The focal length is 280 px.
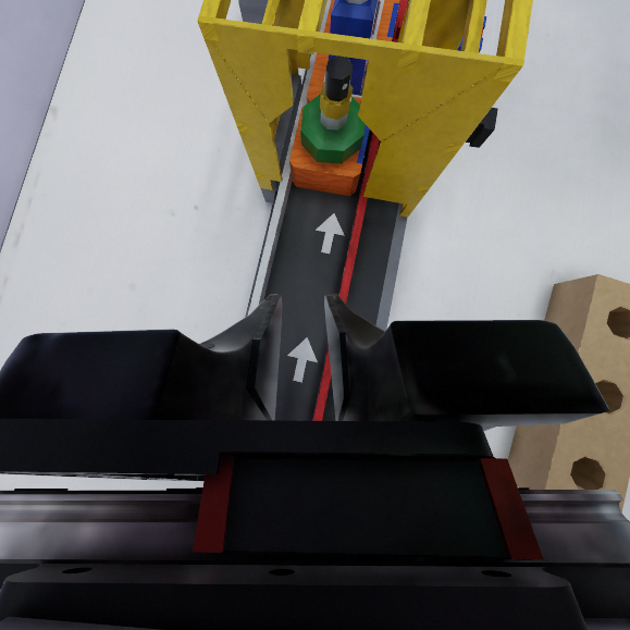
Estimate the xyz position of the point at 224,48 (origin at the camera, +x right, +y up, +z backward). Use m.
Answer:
(-0.044, 0.130, -0.127)

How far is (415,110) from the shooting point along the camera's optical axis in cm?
14.4

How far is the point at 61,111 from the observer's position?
0.30 metres

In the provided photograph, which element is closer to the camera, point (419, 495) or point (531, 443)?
point (419, 495)

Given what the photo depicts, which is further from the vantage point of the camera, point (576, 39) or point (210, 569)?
point (576, 39)

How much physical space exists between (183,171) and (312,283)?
20.0 centimetres

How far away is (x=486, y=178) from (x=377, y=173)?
16.8cm

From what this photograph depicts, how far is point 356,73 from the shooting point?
0.728ft

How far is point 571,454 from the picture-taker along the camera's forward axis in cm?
23.3

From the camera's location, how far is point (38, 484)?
27.2 centimetres

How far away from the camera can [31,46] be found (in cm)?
27.3

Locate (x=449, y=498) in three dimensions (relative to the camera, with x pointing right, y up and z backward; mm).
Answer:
(13, -17, -29)

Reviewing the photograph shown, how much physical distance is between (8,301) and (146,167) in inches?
8.28

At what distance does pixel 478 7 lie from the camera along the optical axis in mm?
169

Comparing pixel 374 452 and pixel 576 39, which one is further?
pixel 576 39

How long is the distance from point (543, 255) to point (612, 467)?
0.611 feet

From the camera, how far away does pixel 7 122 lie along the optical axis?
10.58 inches
